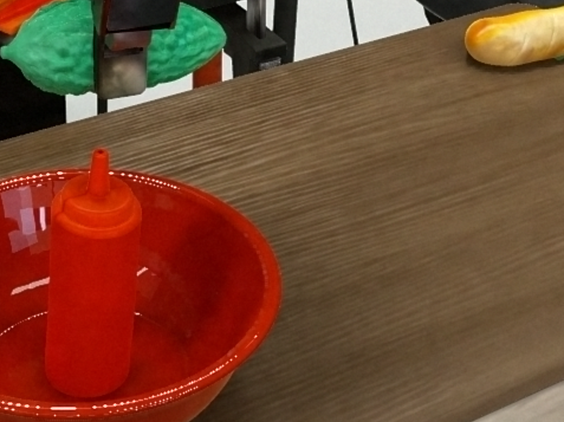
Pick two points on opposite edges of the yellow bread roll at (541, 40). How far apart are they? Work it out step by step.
Actual size ≈ 3.0 cm
Endpoints: (537, 10), (545, 59)
Apparent size = √((545 - 537)² + (59 - 10)²) = 50 px
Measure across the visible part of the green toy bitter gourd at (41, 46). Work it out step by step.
Actual size ≈ 3.9 cm
Endpoints: (0, 49), (92, 44)
Apparent size = √((92 - 0)² + (49 - 44)²) = 92 px
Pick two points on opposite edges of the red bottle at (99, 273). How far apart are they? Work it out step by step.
Actual size ≈ 3.4 cm
Endpoints: (49, 271), (137, 275)
Apparent size = √((137 - 49)² + (275 - 271)²) = 88 px
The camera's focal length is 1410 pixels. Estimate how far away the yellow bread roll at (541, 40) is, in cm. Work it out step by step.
Depth = focal length × actual size / apparent size = 1410 × 3.0 / 50 = 84.6 cm
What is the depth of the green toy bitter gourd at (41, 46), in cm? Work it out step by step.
Depth = focal length × actual size / apparent size = 1410 × 3.9 / 92 = 59.8 cm
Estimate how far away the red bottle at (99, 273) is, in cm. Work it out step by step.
Depth = focal length × actual size / apparent size = 1410 × 3.4 / 88 = 54.5 cm
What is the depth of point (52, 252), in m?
0.541
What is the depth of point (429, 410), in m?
0.578
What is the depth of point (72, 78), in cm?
58.2
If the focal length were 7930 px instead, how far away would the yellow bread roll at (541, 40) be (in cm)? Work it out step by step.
Depth = focal length × actual size / apparent size = 7930 × 3.0 / 50 = 475.8 cm
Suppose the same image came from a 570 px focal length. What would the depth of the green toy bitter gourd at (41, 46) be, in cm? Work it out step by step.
Depth = focal length × actual size / apparent size = 570 × 3.9 / 92 = 24.2 cm
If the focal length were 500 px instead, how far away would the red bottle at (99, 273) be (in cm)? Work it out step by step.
Depth = focal length × actual size / apparent size = 500 × 3.4 / 88 = 19.3 cm
